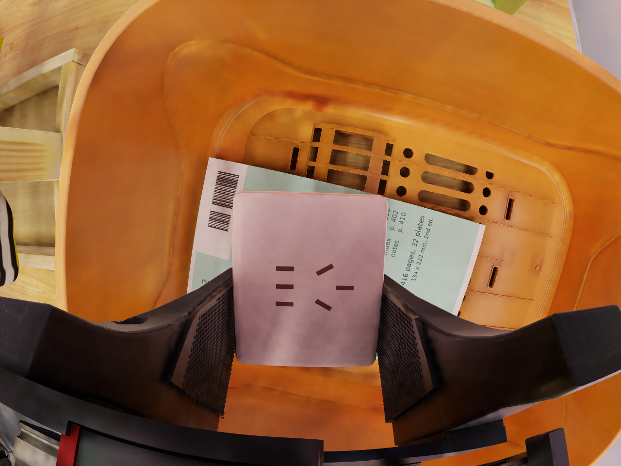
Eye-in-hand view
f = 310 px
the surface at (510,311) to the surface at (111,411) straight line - 12.4 inches
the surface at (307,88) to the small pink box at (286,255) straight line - 6.4 inches
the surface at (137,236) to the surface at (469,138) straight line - 10.4 inches
